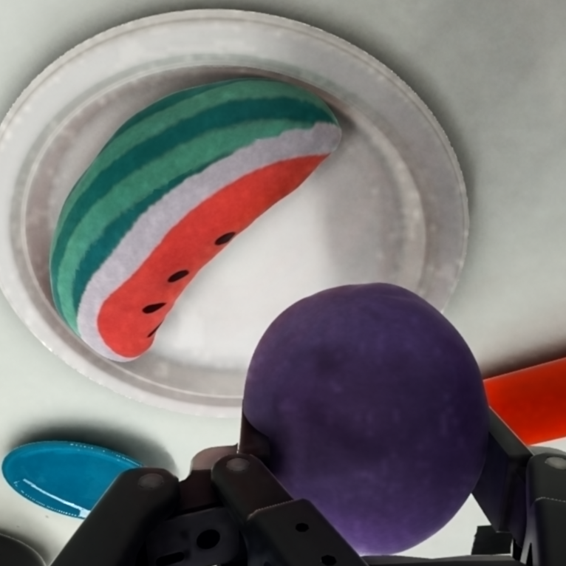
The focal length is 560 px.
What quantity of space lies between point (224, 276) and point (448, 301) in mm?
91

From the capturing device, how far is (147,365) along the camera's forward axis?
0.257 m

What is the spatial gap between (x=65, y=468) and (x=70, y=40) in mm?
239

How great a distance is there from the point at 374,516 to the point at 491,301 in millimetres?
148

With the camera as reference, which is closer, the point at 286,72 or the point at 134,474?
the point at 134,474

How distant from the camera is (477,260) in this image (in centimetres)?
23.6

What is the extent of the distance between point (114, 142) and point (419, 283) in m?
0.123

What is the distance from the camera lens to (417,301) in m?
0.145

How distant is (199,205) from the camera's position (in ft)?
0.549

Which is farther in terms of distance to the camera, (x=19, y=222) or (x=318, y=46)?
(x=19, y=222)

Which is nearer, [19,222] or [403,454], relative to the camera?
[403,454]

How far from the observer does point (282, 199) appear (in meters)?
0.214

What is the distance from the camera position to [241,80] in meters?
0.171

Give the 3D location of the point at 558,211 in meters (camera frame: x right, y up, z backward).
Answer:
(0.104, 0.026, -0.223)

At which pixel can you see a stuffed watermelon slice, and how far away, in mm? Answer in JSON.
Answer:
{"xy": [166, 178], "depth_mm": 164}

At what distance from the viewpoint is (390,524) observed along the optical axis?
0.129m

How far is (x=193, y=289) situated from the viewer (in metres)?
0.240

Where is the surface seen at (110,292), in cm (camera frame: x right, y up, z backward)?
(-5.8, -0.4, -18.7)
